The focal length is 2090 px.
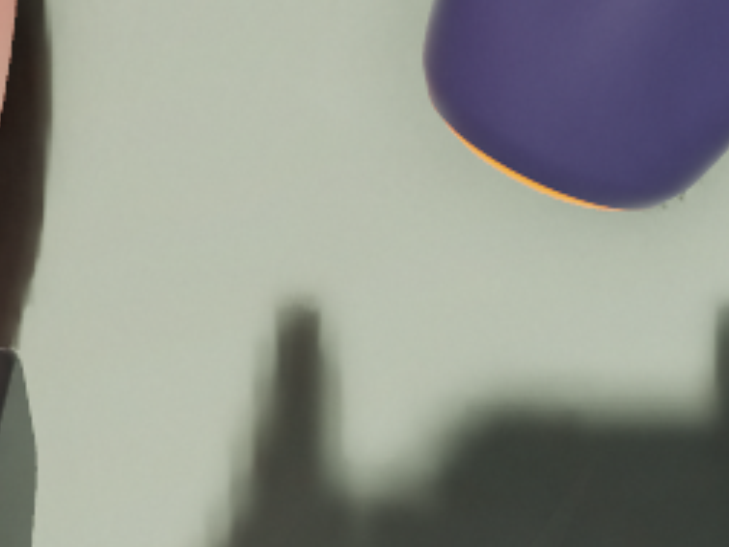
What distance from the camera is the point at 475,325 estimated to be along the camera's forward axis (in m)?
0.222

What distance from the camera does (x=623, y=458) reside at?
0.745 feet

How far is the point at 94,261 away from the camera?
8.79 inches

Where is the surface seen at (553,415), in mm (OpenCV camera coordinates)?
(20, 15, 226)

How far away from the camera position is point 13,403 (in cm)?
11.0

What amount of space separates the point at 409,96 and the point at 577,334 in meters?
0.032

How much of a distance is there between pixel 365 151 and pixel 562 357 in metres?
0.031

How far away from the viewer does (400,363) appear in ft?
0.737

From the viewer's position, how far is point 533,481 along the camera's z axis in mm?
230

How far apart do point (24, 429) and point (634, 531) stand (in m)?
0.129

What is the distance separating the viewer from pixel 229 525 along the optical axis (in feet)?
0.777

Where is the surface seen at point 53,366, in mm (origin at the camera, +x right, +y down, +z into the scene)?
(-34, 10, 230)

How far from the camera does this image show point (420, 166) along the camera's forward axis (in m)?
0.214

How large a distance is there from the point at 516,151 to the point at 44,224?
0.214 ft

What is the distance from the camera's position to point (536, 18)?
171 millimetres

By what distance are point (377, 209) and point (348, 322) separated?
1.4 centimetres

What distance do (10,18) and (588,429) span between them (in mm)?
76

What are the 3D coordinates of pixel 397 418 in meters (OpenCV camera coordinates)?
(0.004, 0.016, 0.228)
